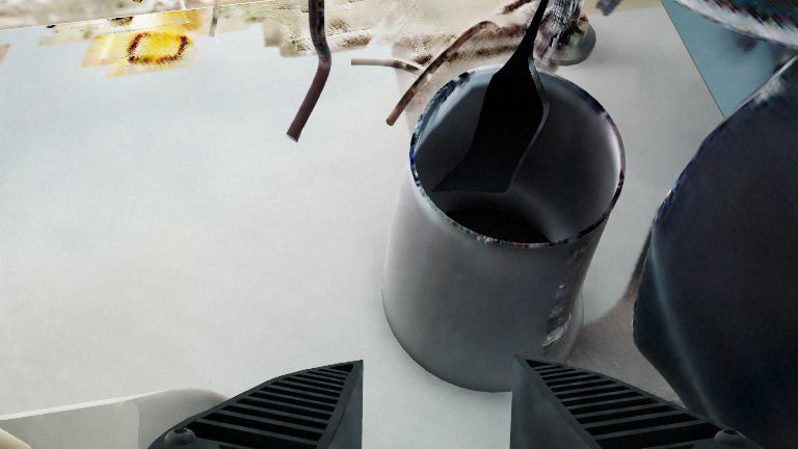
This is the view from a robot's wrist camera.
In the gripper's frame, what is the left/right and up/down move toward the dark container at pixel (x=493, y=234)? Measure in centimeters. right: 3.5, up: 1.9
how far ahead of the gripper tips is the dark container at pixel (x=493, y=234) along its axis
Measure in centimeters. 18.4
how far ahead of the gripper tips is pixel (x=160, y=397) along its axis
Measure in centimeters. 3.8
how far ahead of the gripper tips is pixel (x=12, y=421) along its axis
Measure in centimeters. 3.3
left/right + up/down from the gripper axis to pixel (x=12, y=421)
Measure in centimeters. left: 10.0, down: 1.2
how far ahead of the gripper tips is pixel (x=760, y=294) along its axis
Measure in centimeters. 1.3
